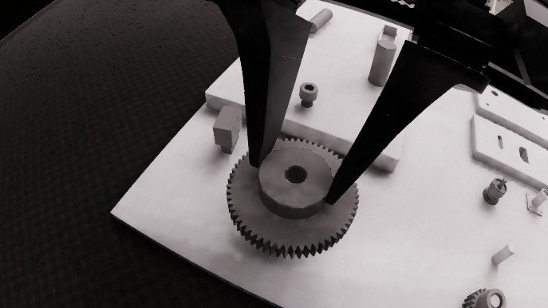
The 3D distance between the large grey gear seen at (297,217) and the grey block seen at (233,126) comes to 81 mm.
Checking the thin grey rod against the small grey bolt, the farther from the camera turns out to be the thin grey rod.
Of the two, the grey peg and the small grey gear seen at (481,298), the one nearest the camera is the small grey gear.
